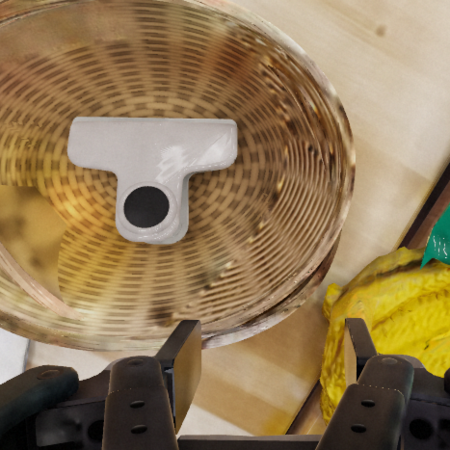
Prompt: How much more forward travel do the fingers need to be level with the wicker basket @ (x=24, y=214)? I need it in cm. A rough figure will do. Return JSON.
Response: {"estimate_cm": 10}

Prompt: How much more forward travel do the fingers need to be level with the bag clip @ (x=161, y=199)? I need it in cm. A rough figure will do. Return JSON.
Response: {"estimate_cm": 8}

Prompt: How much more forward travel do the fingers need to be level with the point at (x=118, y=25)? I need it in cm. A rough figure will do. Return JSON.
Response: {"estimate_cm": 7}

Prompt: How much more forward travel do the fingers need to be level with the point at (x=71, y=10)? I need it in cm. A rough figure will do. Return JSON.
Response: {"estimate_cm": 6}

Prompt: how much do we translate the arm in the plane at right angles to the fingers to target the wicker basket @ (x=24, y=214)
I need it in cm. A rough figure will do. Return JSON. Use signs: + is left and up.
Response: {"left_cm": 14, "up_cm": 4}

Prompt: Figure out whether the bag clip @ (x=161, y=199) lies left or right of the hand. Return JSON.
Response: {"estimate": "left"}

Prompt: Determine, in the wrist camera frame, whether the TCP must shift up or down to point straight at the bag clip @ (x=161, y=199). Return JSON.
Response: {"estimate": "up"}

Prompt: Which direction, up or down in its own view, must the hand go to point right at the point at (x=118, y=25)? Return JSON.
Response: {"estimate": "up"}

